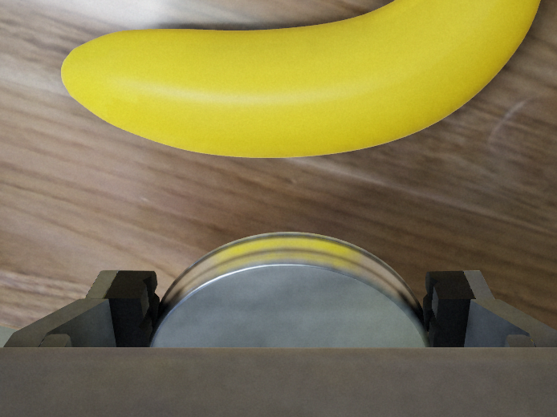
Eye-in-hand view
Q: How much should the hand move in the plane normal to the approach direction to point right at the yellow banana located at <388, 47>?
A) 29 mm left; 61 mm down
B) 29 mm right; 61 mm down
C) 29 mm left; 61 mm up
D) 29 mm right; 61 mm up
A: D
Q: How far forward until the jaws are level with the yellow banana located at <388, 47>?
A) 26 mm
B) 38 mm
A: B
